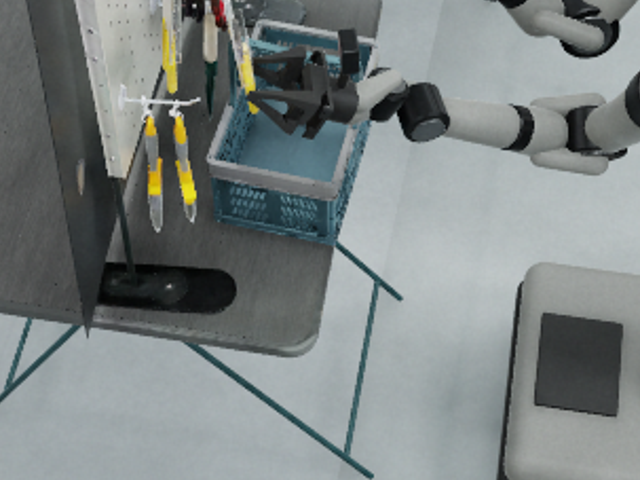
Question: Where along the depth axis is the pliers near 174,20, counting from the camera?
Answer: Roughly 1.83 metres.

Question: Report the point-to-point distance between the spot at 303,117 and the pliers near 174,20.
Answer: Roughly 0.20 metres.

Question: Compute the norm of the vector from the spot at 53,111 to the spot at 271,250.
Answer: Roughly 0.59 metres.

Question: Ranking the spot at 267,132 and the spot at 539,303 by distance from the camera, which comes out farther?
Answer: The spot at 539,303.

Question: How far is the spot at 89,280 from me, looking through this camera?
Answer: Roughly 2.18 metres.

